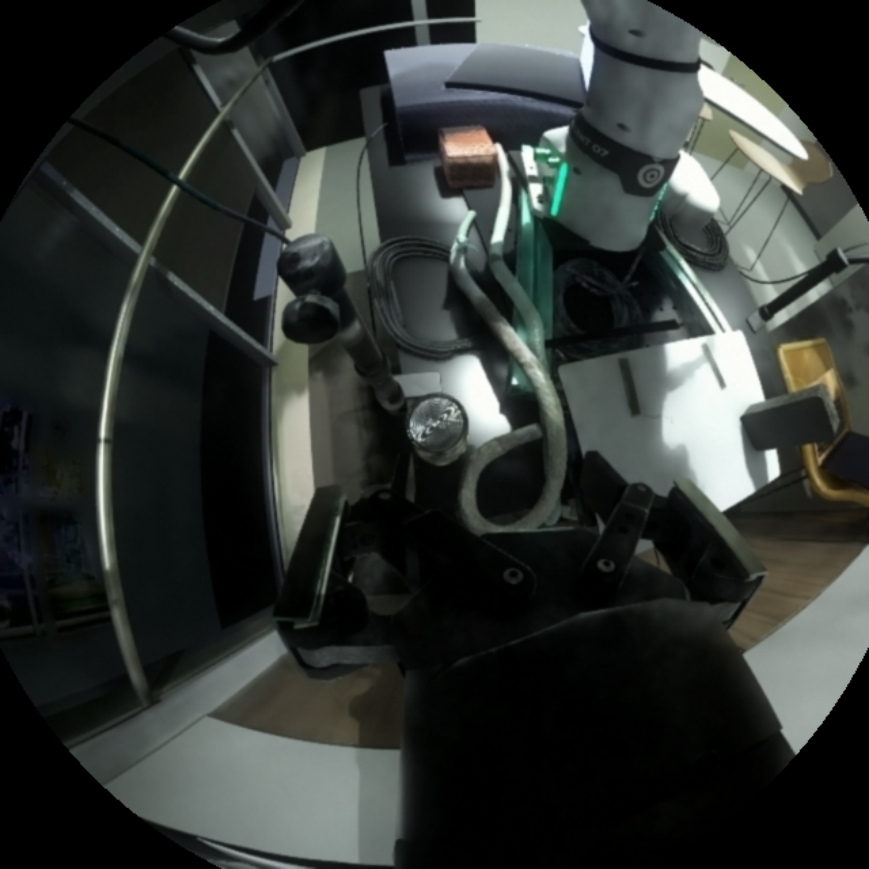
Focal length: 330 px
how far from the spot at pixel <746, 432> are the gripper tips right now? 14.1 inches
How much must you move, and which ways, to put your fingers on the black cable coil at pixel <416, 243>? left by 2.5 inches / up by 6.4 inches / forward by 11.9 inches
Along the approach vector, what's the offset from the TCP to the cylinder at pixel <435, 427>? 4.5 inches
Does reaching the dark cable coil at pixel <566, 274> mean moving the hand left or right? right
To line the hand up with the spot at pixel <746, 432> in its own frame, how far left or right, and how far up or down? right by 13.4 inches / down by 1.0 inches
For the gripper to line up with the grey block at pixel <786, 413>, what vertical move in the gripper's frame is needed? up by 0.8 inches
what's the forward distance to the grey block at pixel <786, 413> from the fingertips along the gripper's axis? 1.9 inches
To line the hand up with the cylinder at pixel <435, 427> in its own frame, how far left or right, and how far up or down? left by 1.4 inches / down by 1.1 inches
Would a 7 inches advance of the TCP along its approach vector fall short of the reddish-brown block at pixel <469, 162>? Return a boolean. true
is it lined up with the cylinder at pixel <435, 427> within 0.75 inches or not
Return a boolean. false
